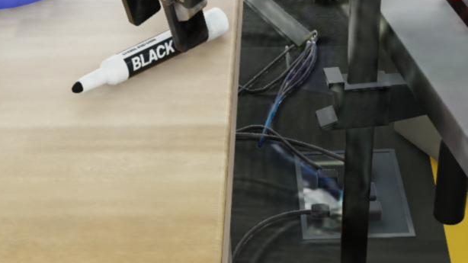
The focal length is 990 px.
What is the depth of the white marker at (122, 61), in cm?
60.1
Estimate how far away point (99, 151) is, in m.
0.547
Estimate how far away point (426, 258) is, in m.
1.532
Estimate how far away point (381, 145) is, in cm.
179.1
